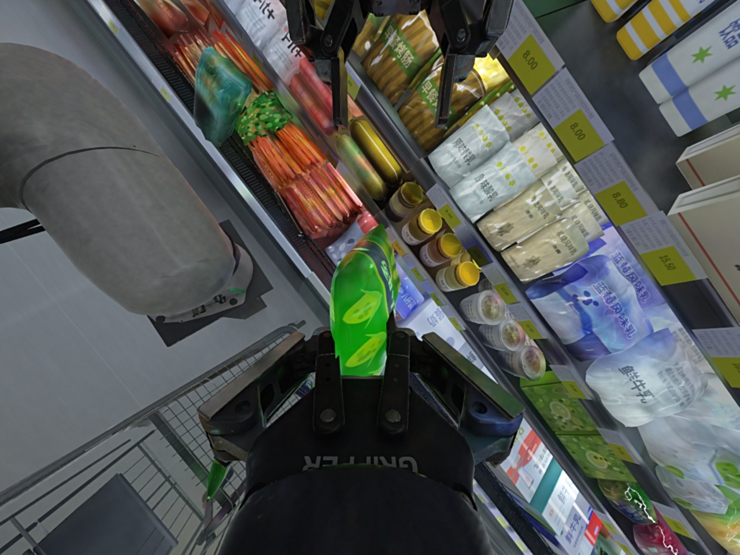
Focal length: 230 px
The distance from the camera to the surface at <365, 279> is 13.5 centimetres.
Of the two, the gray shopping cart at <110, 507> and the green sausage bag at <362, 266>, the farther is the gray shopping cart.
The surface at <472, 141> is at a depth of 42.5 centimetres.
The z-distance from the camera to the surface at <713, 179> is 28.3 centimetres.
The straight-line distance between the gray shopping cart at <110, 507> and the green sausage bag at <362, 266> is 84.3 centimetres.
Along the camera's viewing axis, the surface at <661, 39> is 29.1 centimetres out.
